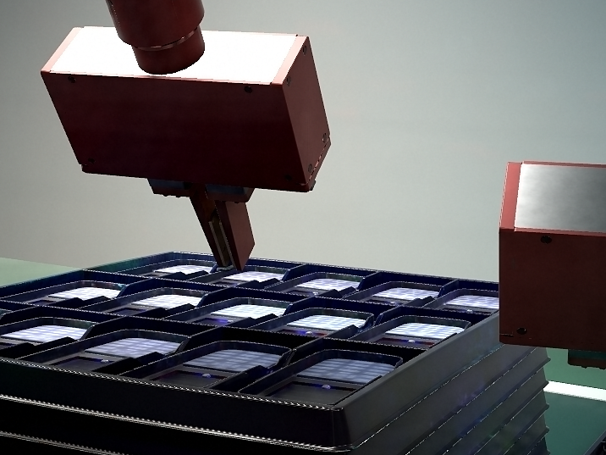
Judging from the image, how far is pixel x=377, y=307 from pixel x=125, y=121 in centimeters? Digits only. 25.4
If I drew a straight line from pixel x=91, y=96 to pixel x=289, y=302, how long would it be in centimeters? Digits only. 25.6
camera-to-pixel x=377, y=307 minus camera-to-pixel x=258, y=370 in centimeters? Digits only. 19.0
